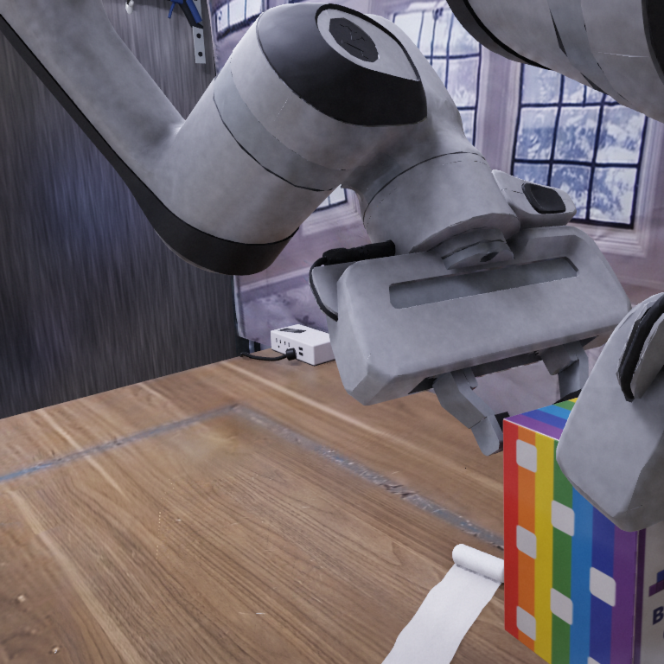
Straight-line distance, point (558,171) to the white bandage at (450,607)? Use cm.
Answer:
53.3 cm.
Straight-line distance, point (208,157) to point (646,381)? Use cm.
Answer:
27.0 cm.
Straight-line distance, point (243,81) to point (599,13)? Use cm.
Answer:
23.4 cm.
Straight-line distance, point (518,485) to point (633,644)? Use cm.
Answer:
8.6 cm.
